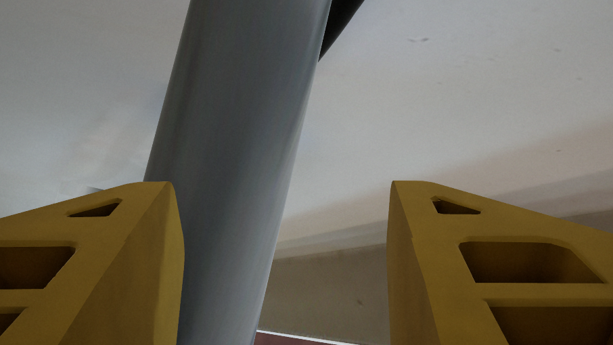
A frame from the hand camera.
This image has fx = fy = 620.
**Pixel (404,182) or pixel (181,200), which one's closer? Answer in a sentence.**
Weighing pixel (181,200) against pixel (404,182) for camera distance, the nearer is pixel (404,182).

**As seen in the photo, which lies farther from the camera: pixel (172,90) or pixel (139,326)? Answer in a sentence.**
In terms of distance to the camera, between pixel (172,90) and pixel (139,326) the larger belongs to pixel (172,90).

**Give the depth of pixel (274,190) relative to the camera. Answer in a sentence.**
By my estimate, pixel (274,190) is 106 millimetres from the camera.

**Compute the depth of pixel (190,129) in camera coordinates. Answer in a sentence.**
The estimated depth of pixel (190,129) from the camera is 102 millimetres.

